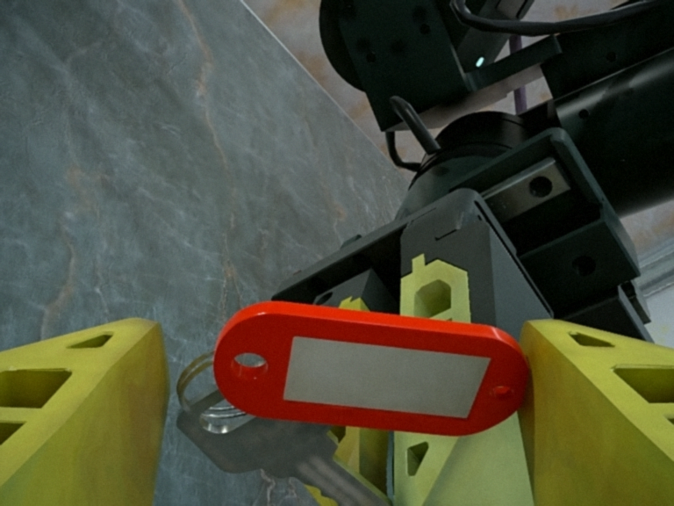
| measured distance the spot at (494, 354) to the red key tag at (444, 371) (metres) | 0.008 |
| distance from camera to the red key tag at (444, 371) (metres) | 0.102 |
| depth of the spot at (261, 456) (metres) | 0.117 |
| the spot at (494, 354) distance from viewpoint (metres) | 0.099 |
| depth to the spot at (297, 50) (metres) | 0.749 |
| distance from camera to the spot at (130, 473) (metres) | 0.090 |
| camera depth of the spot at (240, 145) (metres) | 0.484 |
| depth at the spot at (379, 282) (metres) | 0.187 |
